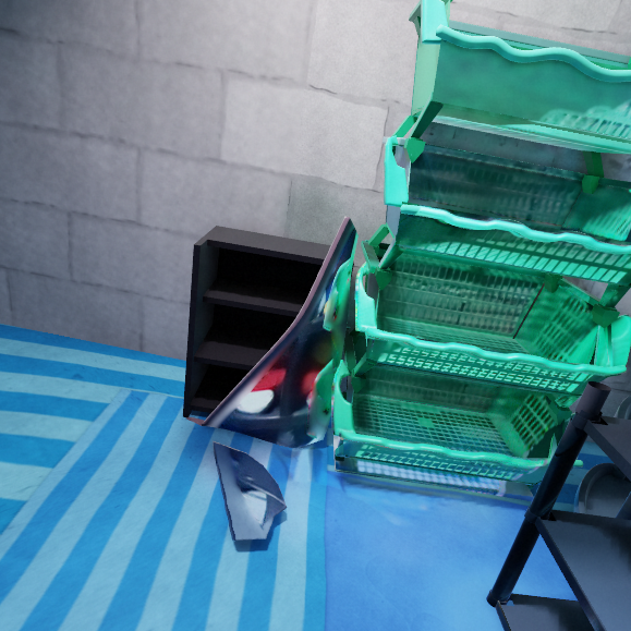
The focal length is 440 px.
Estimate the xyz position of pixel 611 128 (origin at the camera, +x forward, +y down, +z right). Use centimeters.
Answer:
(72.0, -30.2, 47.7)

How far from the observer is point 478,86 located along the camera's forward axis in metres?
0.692

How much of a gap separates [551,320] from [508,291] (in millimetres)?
131

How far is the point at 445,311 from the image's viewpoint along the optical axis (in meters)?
1.167

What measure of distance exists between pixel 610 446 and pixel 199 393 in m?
0.886

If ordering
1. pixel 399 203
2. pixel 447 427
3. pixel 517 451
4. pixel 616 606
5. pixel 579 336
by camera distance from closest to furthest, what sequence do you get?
pixel 616 606, pixel 399 203, pixel 579 336, pixel 517 451, pixel 447 427

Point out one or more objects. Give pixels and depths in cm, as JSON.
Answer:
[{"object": "dark shoe rack", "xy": [262, 344], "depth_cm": 115.3}, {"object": "green stacking basket", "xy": [528, 82], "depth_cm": 68.3}]

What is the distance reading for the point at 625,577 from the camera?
60.5cm

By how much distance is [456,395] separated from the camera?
4.094 feet

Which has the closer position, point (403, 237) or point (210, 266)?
point (403, 237)

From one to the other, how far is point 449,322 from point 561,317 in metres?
0.261

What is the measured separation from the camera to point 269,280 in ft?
3.840

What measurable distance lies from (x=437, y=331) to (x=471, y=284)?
152 millimetres

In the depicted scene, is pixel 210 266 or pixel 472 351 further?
pixel 210 266

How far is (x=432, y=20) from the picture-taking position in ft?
2.161

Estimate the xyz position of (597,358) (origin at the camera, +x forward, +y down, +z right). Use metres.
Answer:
(0.884, 0.085, 0.563)

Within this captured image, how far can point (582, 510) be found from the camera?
37.98 inches

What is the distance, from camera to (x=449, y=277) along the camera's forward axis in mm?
1137
